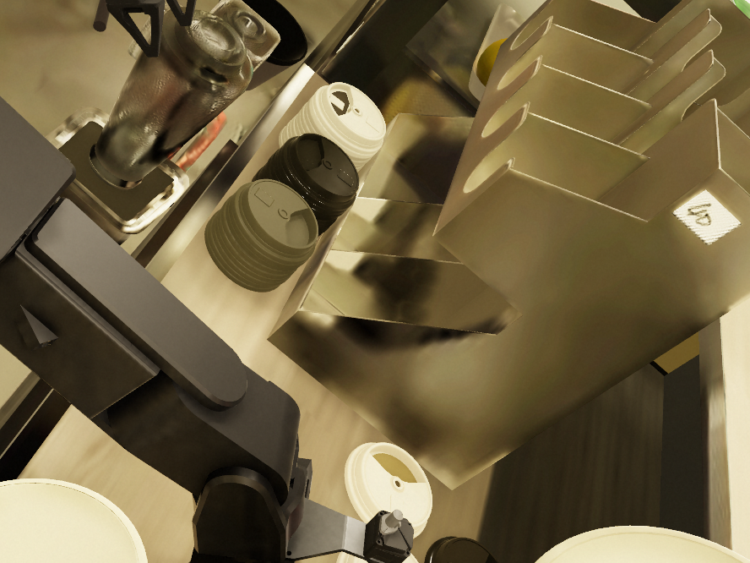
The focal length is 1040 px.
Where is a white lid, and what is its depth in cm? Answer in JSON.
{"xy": [367, 126], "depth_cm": 112.9}
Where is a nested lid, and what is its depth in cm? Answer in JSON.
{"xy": [270, 199], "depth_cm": 97.6}
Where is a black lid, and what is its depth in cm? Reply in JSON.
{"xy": [323, 190], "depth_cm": 103.0}
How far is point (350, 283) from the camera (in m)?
1.03
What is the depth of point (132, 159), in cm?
183.5
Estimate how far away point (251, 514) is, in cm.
61.0
